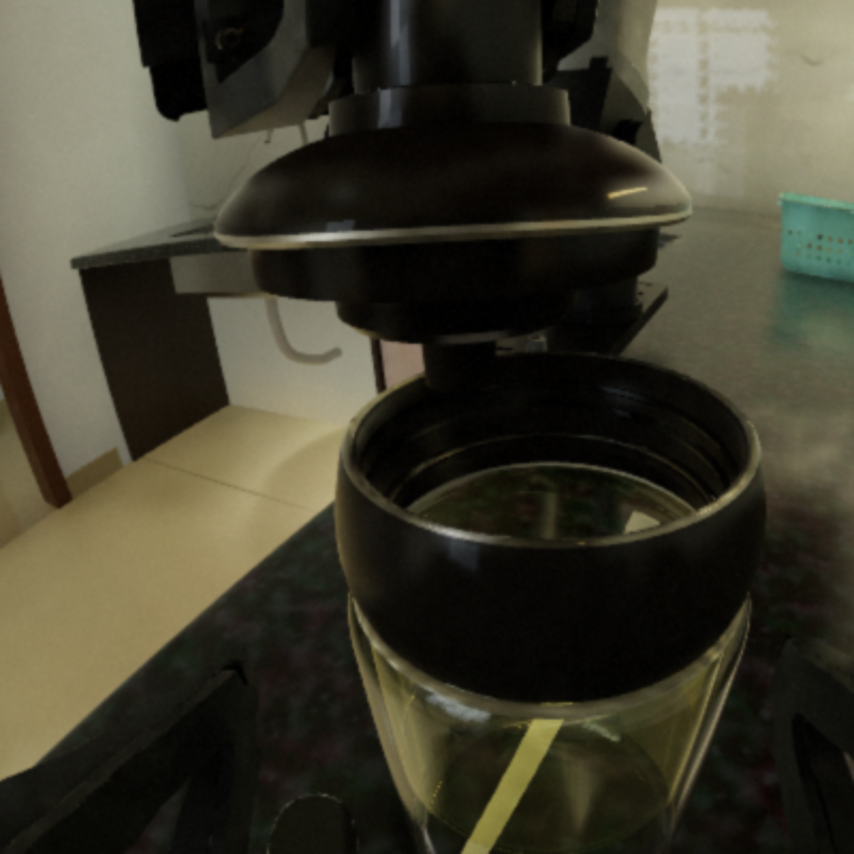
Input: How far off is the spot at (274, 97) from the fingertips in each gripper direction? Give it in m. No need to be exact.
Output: left 0.04, then up 0.09, then forward 0.02
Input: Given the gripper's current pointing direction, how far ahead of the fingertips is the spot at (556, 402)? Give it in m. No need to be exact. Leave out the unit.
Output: 0.03
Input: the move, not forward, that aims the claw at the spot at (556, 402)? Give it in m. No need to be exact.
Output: right 0.01, then up 0.04
